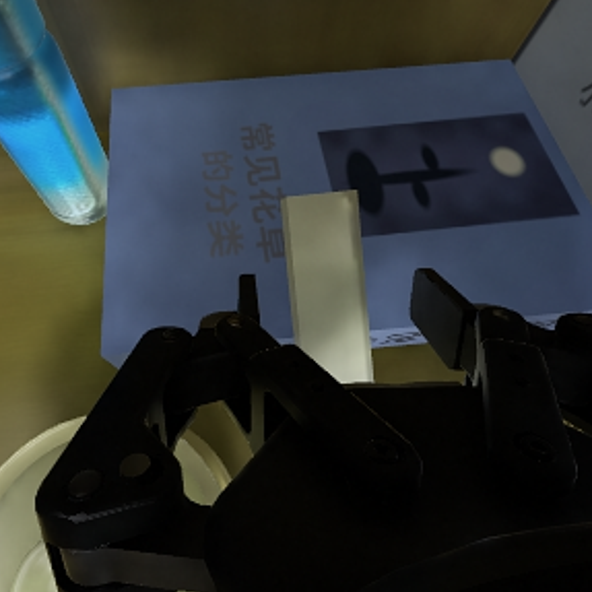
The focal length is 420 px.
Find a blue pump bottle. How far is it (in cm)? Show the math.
Position in the image: (40, 120)
Edge pixels: (6, 151), (88, 116)
Size in the image = sqrt((88 - 6)^2 + (151 - 116)^2) = 89 px
Physical size: about 4.2 cm
Distance from the camera = focal length * physical size / size in the image = 420 * 4.2 / 89 = 19.8 cm
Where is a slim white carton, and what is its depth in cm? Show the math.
Position in the image: (333, 240)
Edge pixels: (289, 291), (364, 285)
Size in the image = sqrt((364 - 289)^2 + (291 - 285)^2) = 75 px
Physical size: about 3.1 cm
Distance from the camera = focal length * physical size / size in the image = 420 * 3.1 / 75 = 17.4 cm
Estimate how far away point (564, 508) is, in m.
0.065
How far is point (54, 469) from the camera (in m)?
0.074
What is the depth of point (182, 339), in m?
0.113
